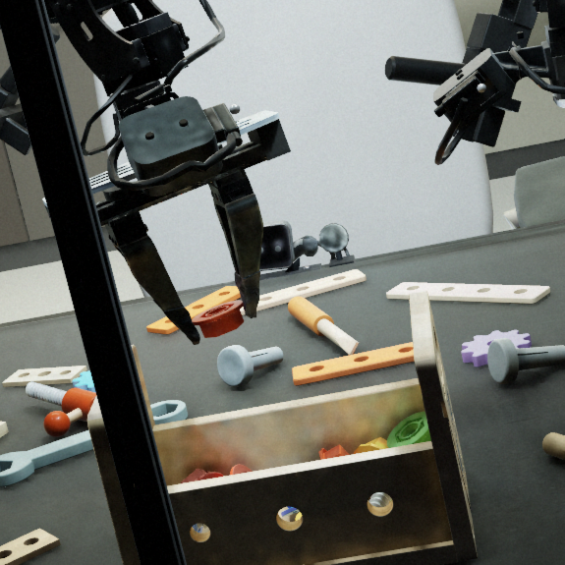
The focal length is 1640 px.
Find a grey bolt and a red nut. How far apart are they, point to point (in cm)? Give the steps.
Grey bolt: at (239, 359), depth ≈ 130.4 cm
Red nut: at (223, 321), depth ≈ 101.7 cm
Gap across the image ≈ 4.3 cm
Depth gap = 130.4 - 101.7 = 28.7 cm
Distance = sqrt(gap across the image^2 + depth gap^2) = sqrt(4.3^2 + 28.7^2) = 29.0 cm
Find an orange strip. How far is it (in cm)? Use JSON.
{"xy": [389, 353], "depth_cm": 130.1}
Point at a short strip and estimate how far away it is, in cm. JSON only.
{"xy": [37, 536], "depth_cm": 110.6}
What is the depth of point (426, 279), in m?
1.485
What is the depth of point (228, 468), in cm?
106.7
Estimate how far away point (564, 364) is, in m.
1.213
